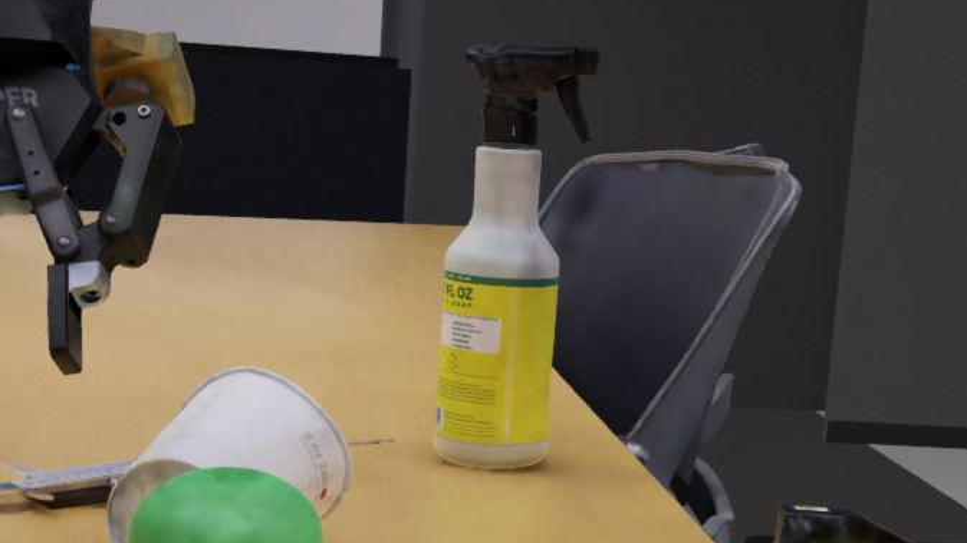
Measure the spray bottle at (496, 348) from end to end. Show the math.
Actual size ≈ 18.7 cm
Edges: (489, 468), (509, 148)
Apparent size = √((509 - 489)² + (468 - 148)²) = 321 px
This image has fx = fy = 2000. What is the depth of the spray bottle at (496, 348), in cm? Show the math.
Distance = focal length · actual size / apparent size = 2000 · 18.7 / 321 = 116.5 cm
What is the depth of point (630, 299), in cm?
177.2
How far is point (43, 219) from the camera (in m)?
0.76
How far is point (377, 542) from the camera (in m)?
0.99
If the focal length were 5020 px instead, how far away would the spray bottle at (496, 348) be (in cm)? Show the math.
Distance = focal length · actual size / apparent size = 5020 · 18.7 / 321 = 292.4 cm
